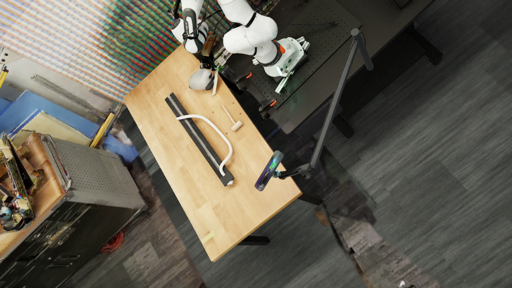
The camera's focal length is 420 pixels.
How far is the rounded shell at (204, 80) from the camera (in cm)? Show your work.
Physical size ≈ 15.5 cm
Edges: (189, 78), (216, 82)
Size in the image = √((216 - 189)² + (82 - 78)²) = 27 px
Depth = focal length · physical size / size in the image = 420 · 15.5 / 27 = 241.1 cm
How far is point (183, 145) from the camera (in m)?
2.44
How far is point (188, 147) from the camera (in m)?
2.42
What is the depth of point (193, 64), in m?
2.54
